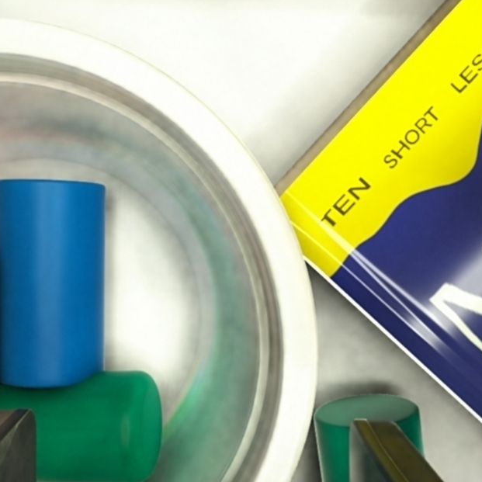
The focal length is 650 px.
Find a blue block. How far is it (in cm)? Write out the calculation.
Pixel: (33, 246)
Opposite edges: (48, 179), (48, 387)
Apparent size = 387 - 179 = 208 px
Real size ~ 5.7 cm
Distance from the camera = focal length * real size / apparent size = 650 * 5.7 / 208 = 17.8 cm
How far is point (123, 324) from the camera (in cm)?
21.0
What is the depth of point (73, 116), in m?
0.175
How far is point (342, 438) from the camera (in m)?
0.184
